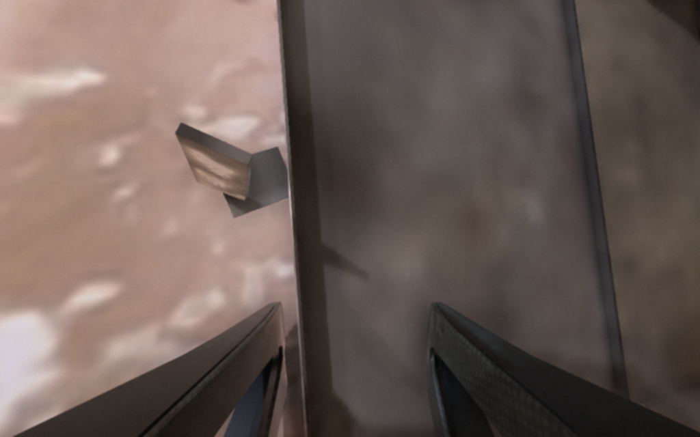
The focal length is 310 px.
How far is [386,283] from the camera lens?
0.085m

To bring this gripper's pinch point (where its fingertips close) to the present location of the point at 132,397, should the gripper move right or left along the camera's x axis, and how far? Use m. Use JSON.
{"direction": "left", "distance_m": 0.029}

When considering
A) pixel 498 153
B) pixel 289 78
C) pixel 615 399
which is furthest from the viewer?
pixel 498 153

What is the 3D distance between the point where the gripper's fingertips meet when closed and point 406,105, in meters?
0.066

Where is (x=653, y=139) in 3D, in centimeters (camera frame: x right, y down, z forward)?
(12.5, -3.3, 12.7)

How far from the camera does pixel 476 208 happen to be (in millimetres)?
103

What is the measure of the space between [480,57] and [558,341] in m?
0.108

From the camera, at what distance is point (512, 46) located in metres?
0.119

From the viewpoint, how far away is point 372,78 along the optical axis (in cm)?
9.0

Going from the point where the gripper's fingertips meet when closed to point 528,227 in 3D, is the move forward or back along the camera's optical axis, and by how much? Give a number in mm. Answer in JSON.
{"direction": "forward", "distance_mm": 27}

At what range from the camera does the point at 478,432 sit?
66 mm

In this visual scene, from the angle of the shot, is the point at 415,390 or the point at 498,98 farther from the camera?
the point at 498,98

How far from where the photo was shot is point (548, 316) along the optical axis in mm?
114

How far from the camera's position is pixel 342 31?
8.7cm

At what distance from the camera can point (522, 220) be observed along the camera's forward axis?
11.2 cm

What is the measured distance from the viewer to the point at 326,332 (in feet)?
0.251

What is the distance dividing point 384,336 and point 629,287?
0.106m

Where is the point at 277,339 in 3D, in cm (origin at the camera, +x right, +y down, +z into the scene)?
(-1.8, 2.9, 7.5)

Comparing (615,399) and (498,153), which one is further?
(498,153)

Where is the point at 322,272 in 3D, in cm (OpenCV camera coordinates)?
(-0.7, 1.4, 7.8)

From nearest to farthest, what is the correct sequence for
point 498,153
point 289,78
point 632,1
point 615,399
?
point 615,399 < point 289,78 < point 498,153 < point 632,1

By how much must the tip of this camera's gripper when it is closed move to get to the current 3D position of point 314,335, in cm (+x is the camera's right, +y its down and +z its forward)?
(-1.0, -0.1, -1.1)

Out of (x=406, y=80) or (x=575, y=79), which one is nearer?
(x=406, y=80)

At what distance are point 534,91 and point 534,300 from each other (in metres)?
0.081

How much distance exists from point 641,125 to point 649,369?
0.097 m

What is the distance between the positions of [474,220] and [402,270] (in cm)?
3.3

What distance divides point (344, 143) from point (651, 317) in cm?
13.9
